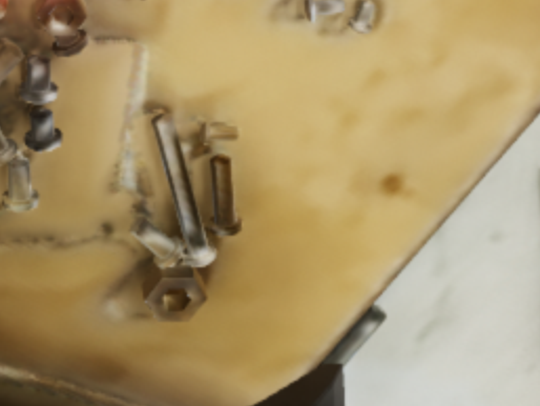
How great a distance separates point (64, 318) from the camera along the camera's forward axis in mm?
293

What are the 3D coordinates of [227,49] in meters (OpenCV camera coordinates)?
(-0.007, -0.027, 0.268)

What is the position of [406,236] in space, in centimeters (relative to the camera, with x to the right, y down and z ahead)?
(2.7, 0.7, 29.6)

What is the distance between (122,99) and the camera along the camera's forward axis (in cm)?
27.0

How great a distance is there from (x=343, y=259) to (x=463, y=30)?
0.174 feet

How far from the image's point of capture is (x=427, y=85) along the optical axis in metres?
0.278

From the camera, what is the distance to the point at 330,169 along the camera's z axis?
0.934 ft

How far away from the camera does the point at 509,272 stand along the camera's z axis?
31.5 cm

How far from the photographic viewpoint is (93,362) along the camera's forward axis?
30.0cm

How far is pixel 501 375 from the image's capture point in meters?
0.329

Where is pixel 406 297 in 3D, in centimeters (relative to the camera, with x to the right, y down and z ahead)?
(2.9, 2.0, 31.4)

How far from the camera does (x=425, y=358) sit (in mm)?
323

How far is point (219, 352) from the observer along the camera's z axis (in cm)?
30.3
